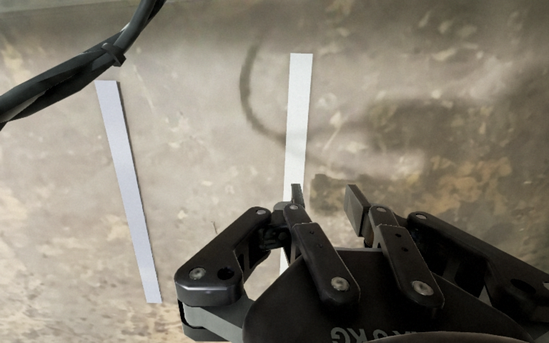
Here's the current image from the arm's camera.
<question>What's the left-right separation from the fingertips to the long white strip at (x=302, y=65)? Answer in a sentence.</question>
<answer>Compared with the fingertips, the long white strip at (x=302, y=65) sits off to the side by 1.5 centimeters left.</answer>
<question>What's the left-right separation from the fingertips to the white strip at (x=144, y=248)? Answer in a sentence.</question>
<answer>Compared with the fingertips, the white strip at (x=144, y=248) sits off to the side by 18.8 centimeters left.</answer>
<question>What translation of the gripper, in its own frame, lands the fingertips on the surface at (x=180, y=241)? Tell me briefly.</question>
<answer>Shift 14.5 centimeters left, 8.4 centimeters down and 4.9 centimeters forward.</answer>
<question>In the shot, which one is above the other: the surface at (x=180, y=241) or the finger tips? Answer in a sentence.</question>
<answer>In the shot, the finger tips are above the surface at (x=180, y=241).</answer>
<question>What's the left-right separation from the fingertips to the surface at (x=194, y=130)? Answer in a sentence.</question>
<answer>Compared with the fingertips, the surface at (x=194, y=130) sits off to the side by 11.4 centimeters left.</answer>
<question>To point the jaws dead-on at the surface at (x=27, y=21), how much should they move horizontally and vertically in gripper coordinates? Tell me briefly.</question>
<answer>The gripper should go 24.3 centimeters left and 13.1 centimeters up.</answer>
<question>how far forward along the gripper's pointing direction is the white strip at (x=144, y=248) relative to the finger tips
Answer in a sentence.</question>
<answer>Counting only the direction the gripper points, the white strip at (x=144, y=248) is ahead of the jaw tips by 4.7 centimeters.</answer>
